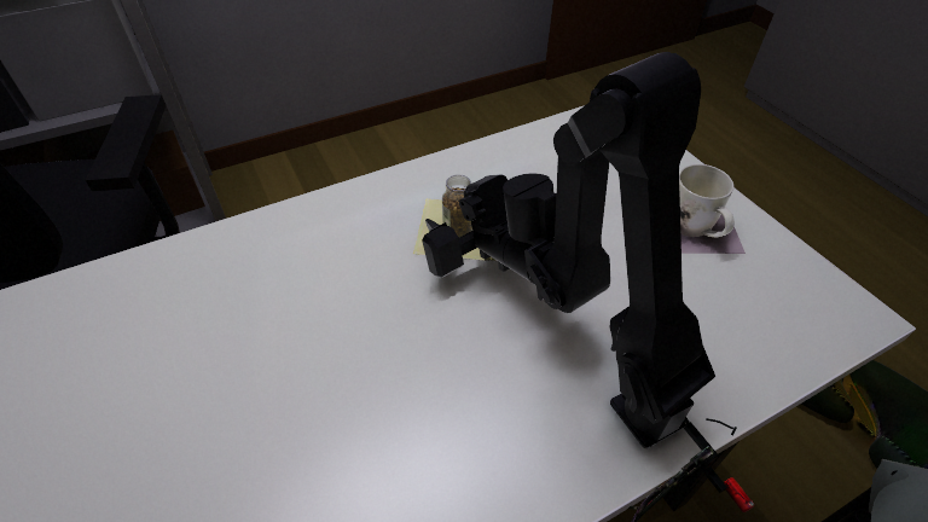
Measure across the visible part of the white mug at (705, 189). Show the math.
Real size ≈ 10.4 cm
Edge pixels: (705, 164), (707, 235)
Size in the image = sqrt((707 - 705)^2 + (235 - 164)^2) = 71 px
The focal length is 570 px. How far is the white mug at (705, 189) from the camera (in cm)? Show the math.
Depth = focal length * real size / size in the image = 570 * 10.4 / 71 = 83.5 cm
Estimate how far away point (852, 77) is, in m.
2.01
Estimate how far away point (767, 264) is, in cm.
81.6
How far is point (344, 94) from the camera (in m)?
2.13
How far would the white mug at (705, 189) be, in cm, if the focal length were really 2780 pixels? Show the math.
Depth = focal length * real size / size in the image = 2780 * 10.4 / 71 = 407.2 cm
